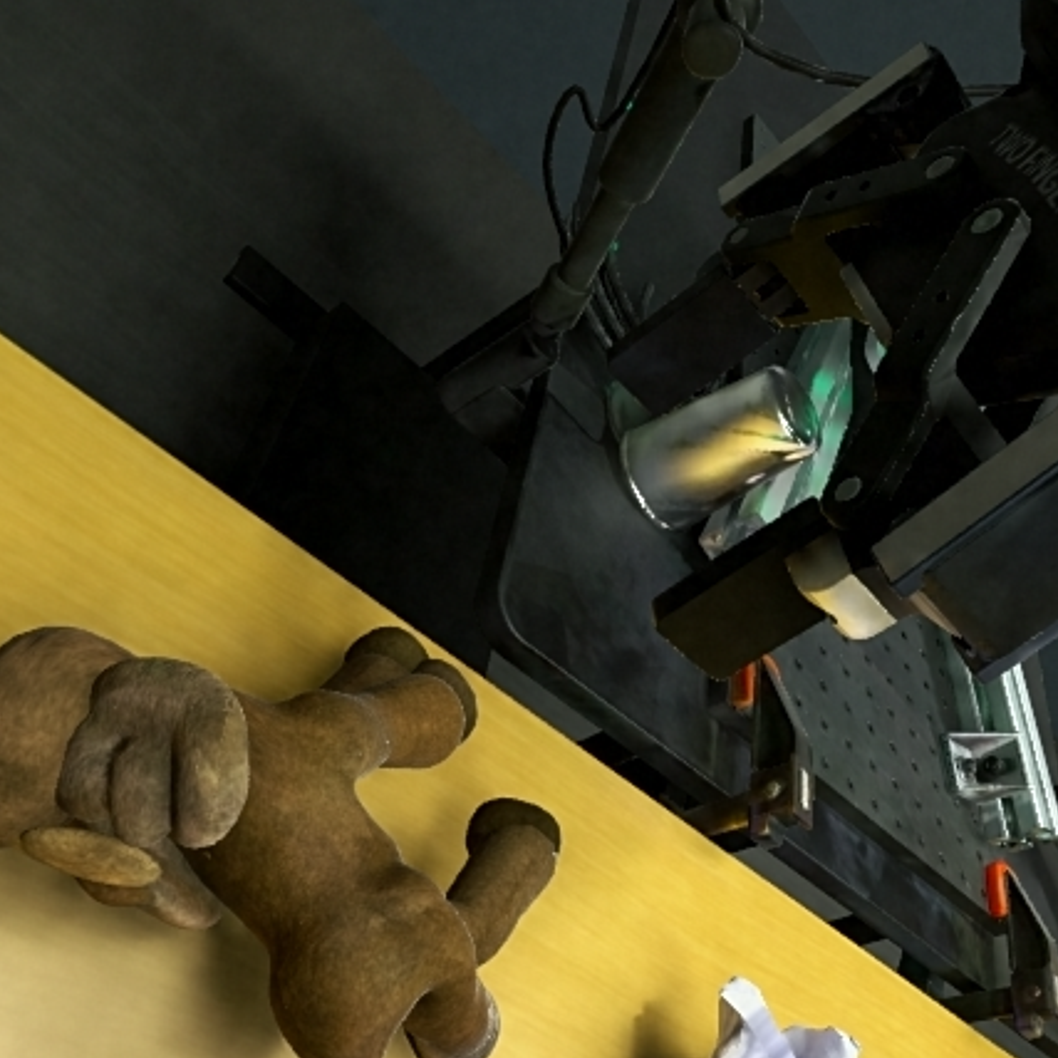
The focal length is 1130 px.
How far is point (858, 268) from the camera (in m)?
0.232
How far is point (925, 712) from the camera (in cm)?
74.7
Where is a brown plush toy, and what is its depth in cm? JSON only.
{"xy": [167, 754], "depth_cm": 25.1}
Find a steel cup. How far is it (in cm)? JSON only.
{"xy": [712, 467], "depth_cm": 57.4}
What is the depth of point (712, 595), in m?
0.203
